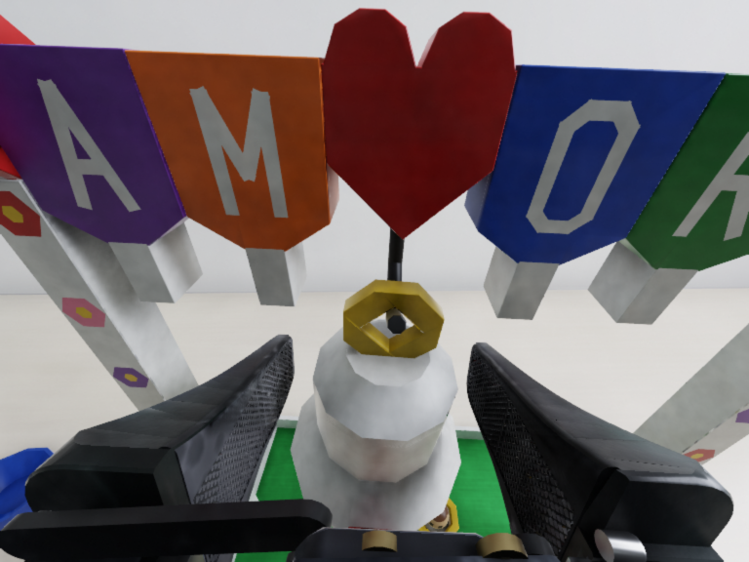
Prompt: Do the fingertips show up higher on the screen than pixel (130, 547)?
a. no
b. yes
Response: b

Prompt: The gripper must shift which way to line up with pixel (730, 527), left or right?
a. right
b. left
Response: a

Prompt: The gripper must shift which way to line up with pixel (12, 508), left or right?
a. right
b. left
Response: b

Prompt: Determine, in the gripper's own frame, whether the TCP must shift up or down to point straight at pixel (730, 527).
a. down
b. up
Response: a

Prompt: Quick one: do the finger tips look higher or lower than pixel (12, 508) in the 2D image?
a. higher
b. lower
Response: a

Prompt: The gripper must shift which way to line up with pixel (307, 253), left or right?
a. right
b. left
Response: b

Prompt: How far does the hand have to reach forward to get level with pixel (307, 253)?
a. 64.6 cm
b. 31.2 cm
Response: b

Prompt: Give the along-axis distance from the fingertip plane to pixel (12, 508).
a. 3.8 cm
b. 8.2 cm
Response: a

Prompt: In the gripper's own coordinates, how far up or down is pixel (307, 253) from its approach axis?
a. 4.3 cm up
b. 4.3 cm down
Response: b

